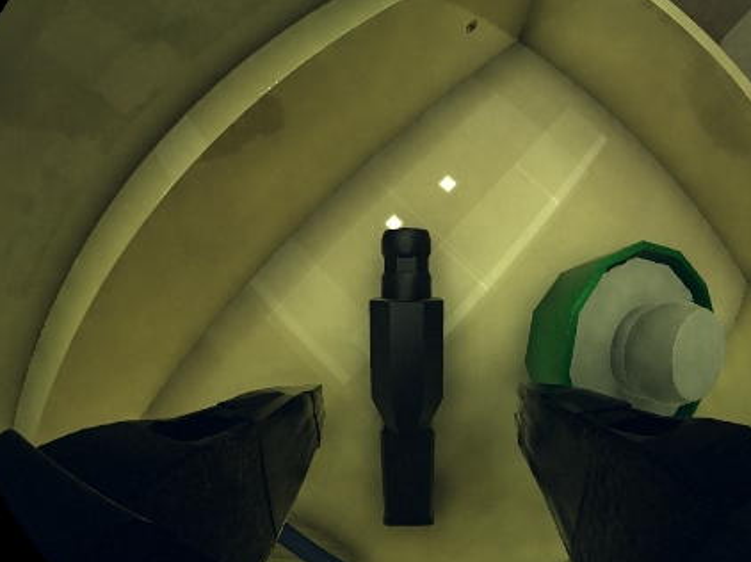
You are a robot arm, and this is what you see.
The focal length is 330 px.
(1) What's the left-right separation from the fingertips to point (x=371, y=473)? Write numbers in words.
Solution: Left sixteen millimetres
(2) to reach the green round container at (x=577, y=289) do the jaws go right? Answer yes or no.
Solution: Yes
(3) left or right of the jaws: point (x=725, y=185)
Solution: Right
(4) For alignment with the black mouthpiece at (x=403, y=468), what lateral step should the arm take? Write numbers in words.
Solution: Left four millimetres
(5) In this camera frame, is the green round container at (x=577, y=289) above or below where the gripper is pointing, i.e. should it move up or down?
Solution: Up
